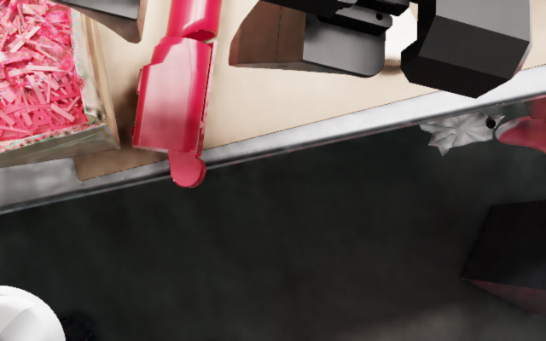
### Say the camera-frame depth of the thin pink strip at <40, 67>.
33.9 cm

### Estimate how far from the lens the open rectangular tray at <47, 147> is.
30.2 cm

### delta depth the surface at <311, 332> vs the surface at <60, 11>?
79.9 cm

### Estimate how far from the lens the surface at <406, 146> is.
119.8 cm

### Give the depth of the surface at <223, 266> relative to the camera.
113.8 cm

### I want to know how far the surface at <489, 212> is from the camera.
120.0 cm

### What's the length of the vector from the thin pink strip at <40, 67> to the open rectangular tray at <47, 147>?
5.7 cm

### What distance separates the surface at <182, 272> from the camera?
112.8 cm

